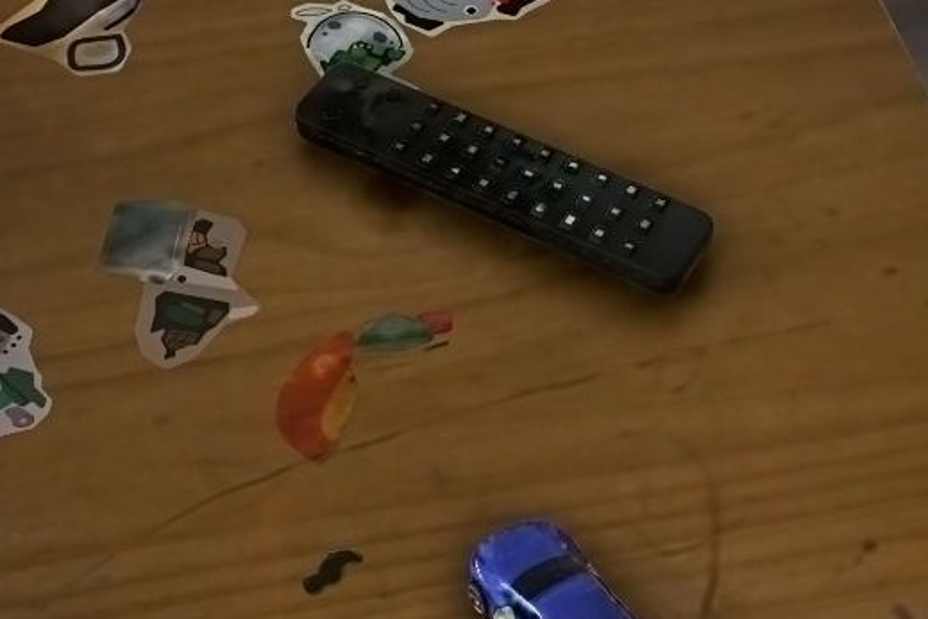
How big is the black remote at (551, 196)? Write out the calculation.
True size ≈ 15.6 cm
Edges: (307, 92), (699, 260)
Apparent size = √((699 − 307)² + (260 − 92)²) = 426 px
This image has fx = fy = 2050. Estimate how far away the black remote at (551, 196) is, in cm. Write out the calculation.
Distance = focal length × true size ÷ apparent size = 2050 × 15.6 ÷ 426 = 75.1 cm
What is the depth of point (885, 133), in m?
0.74
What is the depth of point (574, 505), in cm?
64.7
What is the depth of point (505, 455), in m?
0.66
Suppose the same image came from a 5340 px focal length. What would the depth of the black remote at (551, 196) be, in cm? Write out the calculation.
Distance = focal length × true size ÷ apparent size = 5340 × 15.6 ÷ 426 = 195.5 cm
